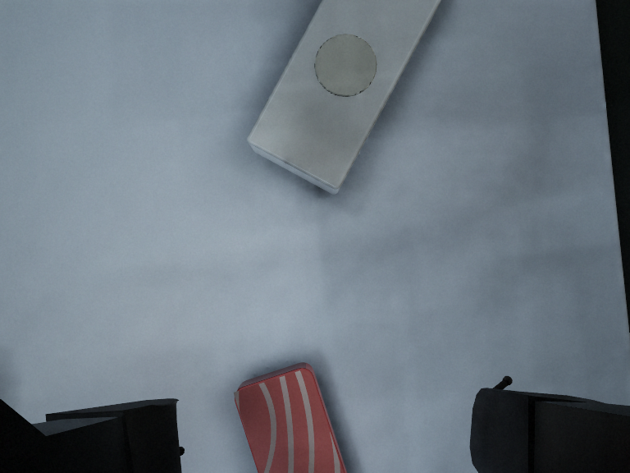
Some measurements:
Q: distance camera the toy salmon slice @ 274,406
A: roughly 204 mm
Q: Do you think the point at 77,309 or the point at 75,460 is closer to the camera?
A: the point at 75,460
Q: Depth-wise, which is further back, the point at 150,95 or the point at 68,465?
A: the point at 150,95
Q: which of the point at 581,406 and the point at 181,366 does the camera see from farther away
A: the point at 181,366
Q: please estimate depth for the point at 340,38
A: roughly 195 mm
